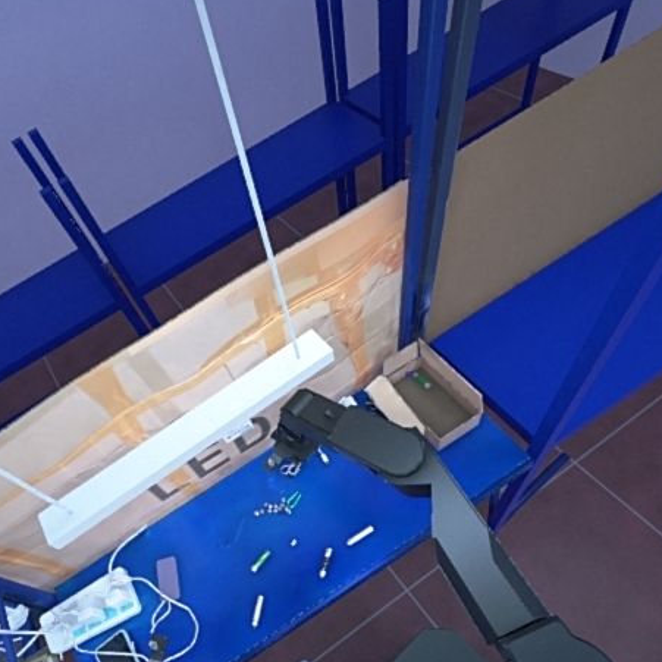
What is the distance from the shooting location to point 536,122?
43.39 inches

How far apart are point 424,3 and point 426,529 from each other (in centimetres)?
92.8

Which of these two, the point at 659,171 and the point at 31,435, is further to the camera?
the point at 659,171

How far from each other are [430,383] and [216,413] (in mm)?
909

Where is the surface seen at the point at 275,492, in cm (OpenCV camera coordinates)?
(-14.2, 40.4, 115.9)

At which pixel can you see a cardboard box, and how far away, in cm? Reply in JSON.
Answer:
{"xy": [408, 399], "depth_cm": 126.5}

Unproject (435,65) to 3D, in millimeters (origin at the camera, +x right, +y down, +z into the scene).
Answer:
(134, -360, 789)

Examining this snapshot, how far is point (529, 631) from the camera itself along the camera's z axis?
0.614 meters

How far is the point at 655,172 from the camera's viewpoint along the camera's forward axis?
1570 millimetres

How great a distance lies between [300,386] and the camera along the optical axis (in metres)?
1.154

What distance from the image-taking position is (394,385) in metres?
1.297

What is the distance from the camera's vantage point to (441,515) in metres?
0.742

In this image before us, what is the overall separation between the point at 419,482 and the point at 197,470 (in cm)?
58.9

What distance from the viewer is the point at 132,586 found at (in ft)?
3.402

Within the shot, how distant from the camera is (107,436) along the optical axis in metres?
0.875

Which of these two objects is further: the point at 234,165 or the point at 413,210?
the point at 234,165

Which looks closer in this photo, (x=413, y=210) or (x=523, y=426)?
(x=413, y=210)

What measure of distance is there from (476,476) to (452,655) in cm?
64.7
